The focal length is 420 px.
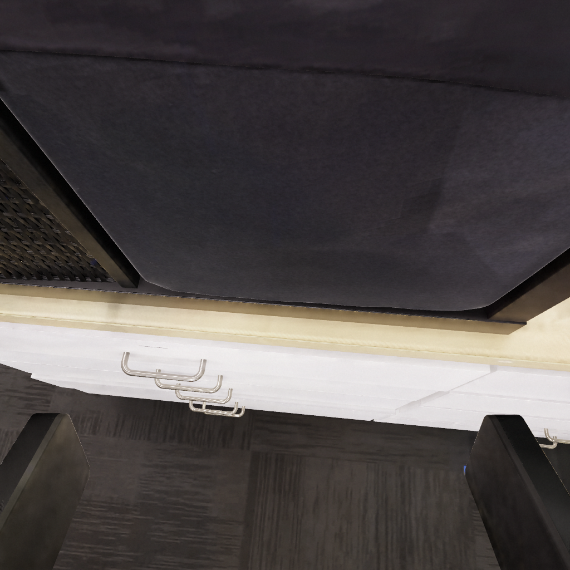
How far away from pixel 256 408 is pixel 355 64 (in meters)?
1.02

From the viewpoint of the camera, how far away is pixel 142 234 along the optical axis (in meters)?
0.30

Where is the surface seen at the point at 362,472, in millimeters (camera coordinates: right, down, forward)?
(215, 518, 1175)

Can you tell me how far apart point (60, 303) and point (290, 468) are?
912mm

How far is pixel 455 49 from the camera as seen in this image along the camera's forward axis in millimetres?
150

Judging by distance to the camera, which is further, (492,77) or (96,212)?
(96,212)

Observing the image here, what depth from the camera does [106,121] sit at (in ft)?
0.66

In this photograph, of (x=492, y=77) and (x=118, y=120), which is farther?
(x=118, y=120)

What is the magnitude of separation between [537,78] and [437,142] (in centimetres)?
4.6

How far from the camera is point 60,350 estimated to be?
0.58m

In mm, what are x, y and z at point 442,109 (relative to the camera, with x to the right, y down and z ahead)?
(66, -74, 179)

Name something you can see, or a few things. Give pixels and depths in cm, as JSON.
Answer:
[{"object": "counter drawer", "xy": [453, 402], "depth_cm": 66.4}]

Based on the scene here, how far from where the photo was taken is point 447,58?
0.15 m

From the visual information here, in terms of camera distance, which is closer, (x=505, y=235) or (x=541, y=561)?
(x=541, y=561)

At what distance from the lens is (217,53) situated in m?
0.16

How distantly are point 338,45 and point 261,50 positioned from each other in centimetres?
2.8

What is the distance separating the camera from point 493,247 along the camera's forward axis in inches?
11.01

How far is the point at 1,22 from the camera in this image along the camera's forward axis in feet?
0.51
